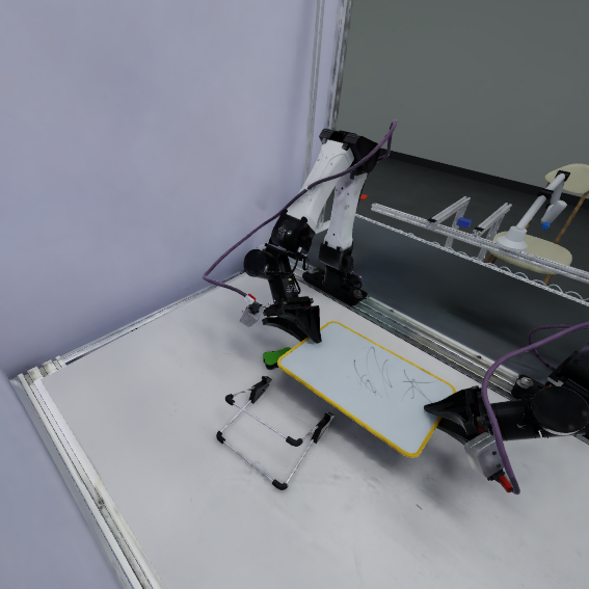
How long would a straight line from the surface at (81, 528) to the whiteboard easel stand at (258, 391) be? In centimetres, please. about 35.1 centimeters
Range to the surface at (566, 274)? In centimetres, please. about 133.8 centimeters
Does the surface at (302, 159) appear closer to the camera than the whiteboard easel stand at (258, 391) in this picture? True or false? false
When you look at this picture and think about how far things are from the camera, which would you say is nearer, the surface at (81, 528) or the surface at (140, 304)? the surface at (81, 528)
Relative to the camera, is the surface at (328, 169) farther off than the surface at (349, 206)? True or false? false
